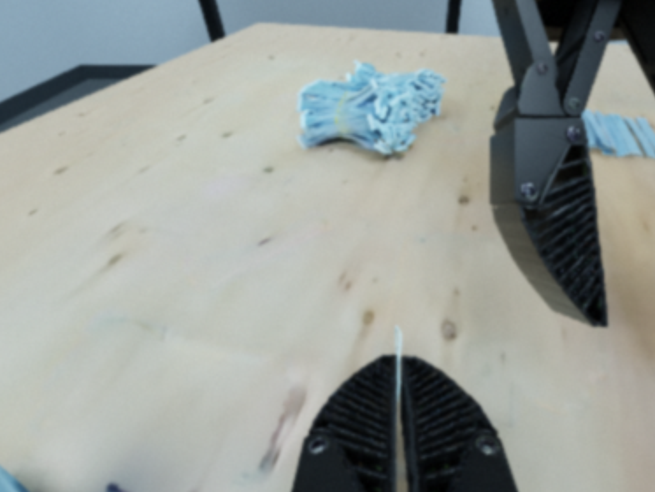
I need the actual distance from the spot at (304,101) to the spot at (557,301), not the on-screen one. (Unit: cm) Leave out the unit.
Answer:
28.5
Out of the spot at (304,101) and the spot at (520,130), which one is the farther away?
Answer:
spot at (304,101)
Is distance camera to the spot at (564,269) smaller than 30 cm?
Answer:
yes
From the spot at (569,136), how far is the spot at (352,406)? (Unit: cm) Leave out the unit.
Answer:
11.5
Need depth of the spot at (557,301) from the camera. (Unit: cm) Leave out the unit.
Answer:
11.7
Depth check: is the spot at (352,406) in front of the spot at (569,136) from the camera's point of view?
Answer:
no
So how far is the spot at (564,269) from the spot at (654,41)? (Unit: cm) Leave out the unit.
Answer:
10.1
